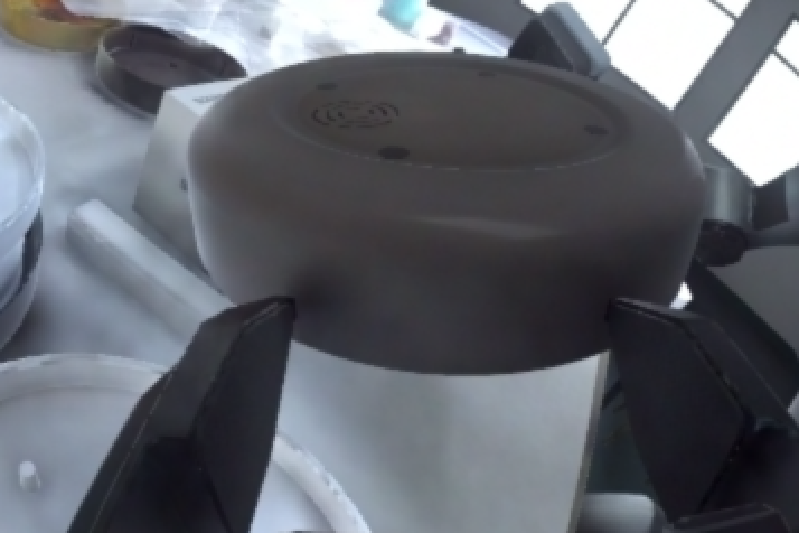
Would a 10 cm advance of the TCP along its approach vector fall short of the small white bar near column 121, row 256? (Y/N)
Y.

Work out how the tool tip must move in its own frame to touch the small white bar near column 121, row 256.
18.5 cm to the left; 5.9 cm down; 14.5 cm forward.

